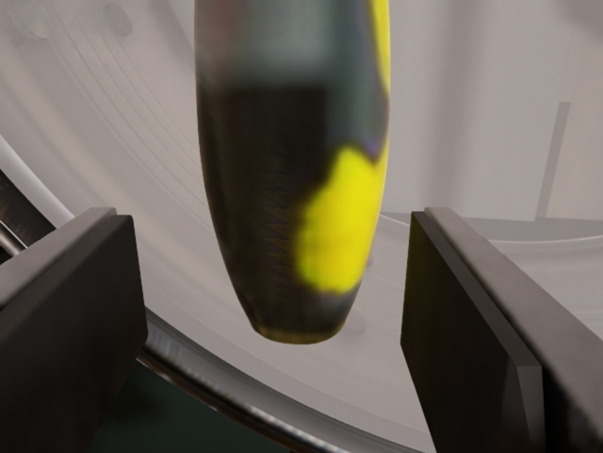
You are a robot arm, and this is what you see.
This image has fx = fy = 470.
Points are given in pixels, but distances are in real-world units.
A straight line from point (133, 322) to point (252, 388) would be 5 cm long.
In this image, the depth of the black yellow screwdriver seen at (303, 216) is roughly 7 cm.
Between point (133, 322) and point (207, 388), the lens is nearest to point (133, 322).
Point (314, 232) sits 7 cm from the camera.
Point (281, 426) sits 11 cm from the camera.
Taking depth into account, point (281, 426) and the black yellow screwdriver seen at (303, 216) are 7 cm apart.
